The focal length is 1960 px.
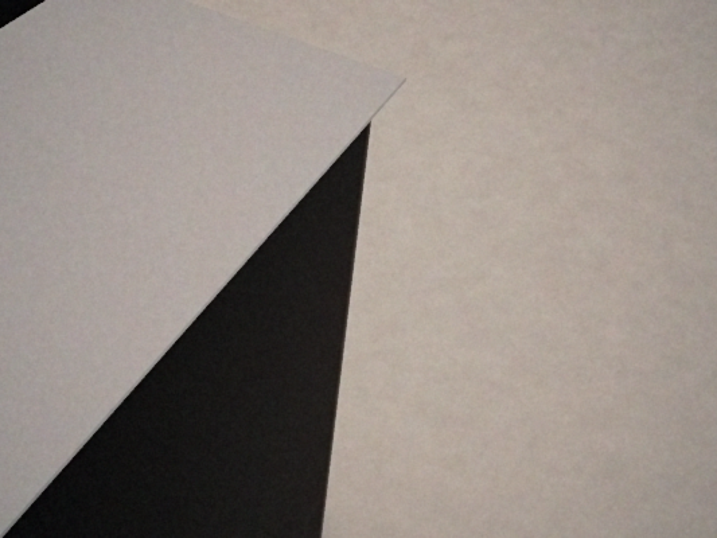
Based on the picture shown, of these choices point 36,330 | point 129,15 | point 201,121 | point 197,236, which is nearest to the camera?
point 36,330

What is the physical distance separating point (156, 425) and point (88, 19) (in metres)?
0.284

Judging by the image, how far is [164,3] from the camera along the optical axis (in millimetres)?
1188

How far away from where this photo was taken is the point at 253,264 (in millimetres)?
1056

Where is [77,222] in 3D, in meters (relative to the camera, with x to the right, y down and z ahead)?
(-0.147, -0.024, 1.023)

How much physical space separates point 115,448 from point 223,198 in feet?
0.519

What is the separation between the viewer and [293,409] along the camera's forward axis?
1.218 meters

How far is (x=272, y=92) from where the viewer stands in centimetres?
112.8

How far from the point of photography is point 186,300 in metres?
0.984

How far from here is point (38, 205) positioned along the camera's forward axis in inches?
40.58

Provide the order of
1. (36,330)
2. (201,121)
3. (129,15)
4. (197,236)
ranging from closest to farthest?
(36,330) → (197,236) → (201,121) → (129,15)

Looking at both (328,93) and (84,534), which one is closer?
(84,534)

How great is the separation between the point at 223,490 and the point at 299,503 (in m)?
0.164

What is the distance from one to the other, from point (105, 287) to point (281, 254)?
0.137 m

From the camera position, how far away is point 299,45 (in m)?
1.167

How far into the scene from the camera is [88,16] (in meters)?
1.169

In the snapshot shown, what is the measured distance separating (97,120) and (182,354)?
0.163 meters

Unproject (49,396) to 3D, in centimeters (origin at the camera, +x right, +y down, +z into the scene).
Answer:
(-14.6, 6.0, 92.4)

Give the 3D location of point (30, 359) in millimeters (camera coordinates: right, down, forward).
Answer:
(-158, 44, 942)

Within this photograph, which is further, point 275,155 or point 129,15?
point 129,15

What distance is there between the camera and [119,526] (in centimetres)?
101.1

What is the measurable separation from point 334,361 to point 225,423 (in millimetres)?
167
